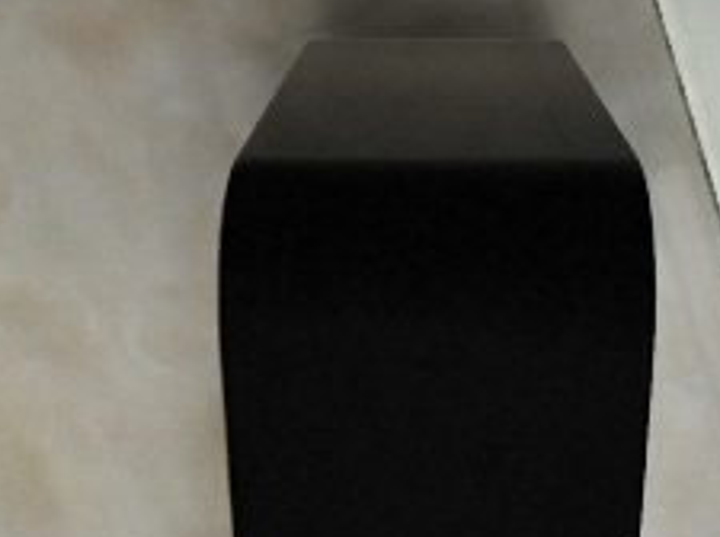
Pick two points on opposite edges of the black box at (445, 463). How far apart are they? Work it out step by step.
Physical size ≈ 4.0 cm
Edge pixels: (227, 463), (646, 463)
Size in pixels = 646 - 227 = 419 px
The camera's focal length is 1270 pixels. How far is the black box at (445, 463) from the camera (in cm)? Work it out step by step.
Depth = focal length * physical size / size in pixels = 1270 * 4.0 / 419 = 12.1 cm
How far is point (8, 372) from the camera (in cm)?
23.7
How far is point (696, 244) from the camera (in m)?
0.228
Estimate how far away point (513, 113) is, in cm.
14.6
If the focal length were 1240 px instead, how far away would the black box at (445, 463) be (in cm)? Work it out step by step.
Depth = focal length * physical size / size in pixels = 1240 * 4.0 / 419 = 11.8 cm
